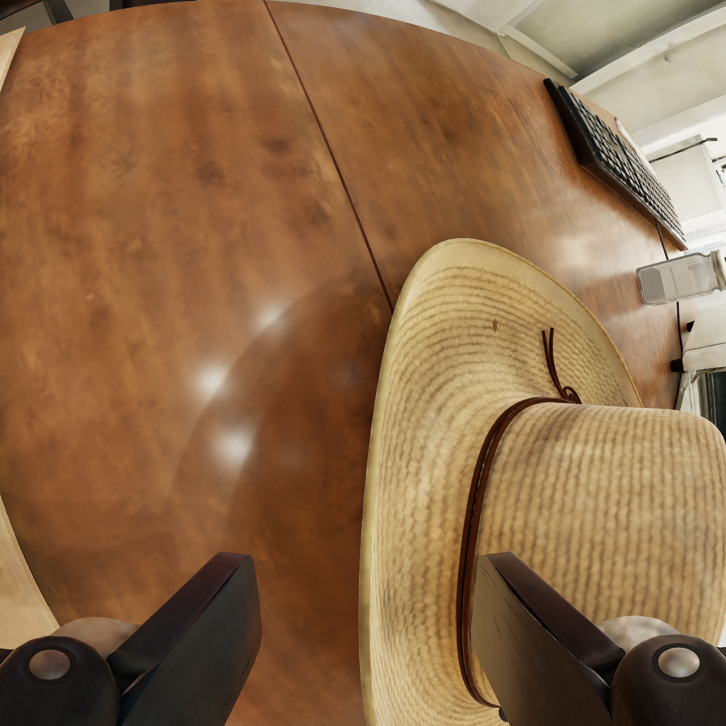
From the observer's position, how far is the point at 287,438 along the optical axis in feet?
0.430

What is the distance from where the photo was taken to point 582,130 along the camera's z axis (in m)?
0.270

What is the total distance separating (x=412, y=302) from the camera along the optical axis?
5.52 inches

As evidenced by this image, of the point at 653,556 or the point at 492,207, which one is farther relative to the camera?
the point at 492,207

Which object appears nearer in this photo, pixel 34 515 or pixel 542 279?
pixel 34 515

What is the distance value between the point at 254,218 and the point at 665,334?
491 mm

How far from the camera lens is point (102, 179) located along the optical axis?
0.103 metres

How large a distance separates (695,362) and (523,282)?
35.0 centimetres

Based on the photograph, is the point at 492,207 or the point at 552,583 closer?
the point at 552,583

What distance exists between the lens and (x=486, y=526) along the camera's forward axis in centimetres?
10.4

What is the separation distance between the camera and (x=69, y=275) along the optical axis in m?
0.097

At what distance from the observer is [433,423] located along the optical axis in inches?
5.54

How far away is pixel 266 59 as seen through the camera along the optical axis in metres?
0.139

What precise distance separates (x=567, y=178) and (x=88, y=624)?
37.8 centimetres

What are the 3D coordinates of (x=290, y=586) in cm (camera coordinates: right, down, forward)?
(-2.9, 8.9, 12.4)

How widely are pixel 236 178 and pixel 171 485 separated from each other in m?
0.120

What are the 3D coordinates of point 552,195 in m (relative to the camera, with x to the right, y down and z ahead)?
(0.151, -0.133, 0.242)
